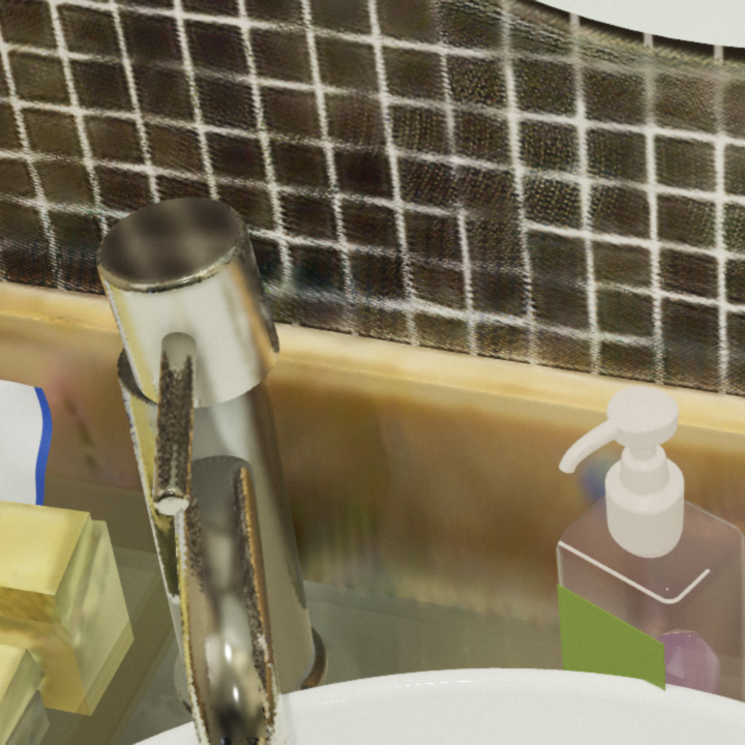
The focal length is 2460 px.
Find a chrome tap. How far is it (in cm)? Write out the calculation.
Location: (153, 281)
Opposite edges: (130, 366), (277, 332)
Apparent size = sqrt((277 - 130)**2 + (366 - 332)**2) = 151 px
Physical size ~ 4.6 cm
Distance from the camera = focal length * physical size / apparent size = 2460 * 4.6 / 151 = 74.9 cm
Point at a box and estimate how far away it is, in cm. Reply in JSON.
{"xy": [32, 717], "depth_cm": 84.1}
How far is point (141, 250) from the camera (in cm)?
73.7
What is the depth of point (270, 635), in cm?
71.9
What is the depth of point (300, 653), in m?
0.854
